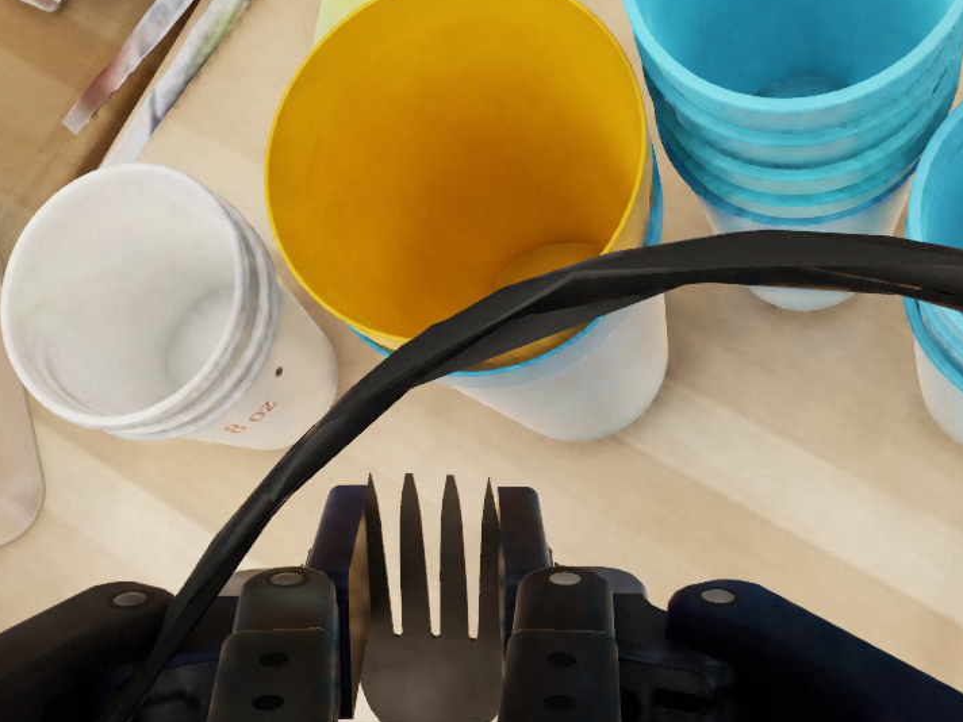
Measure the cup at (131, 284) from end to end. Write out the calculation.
Actual size ≈ 7.9 cm
Endpoints: (27, 389), (217, 198)
Size in pixels = √((217 − 27)² + (389 − 198)²) = 269 px
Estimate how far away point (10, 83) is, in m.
0.558
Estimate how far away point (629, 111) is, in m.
0.310
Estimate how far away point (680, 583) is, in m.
0.444
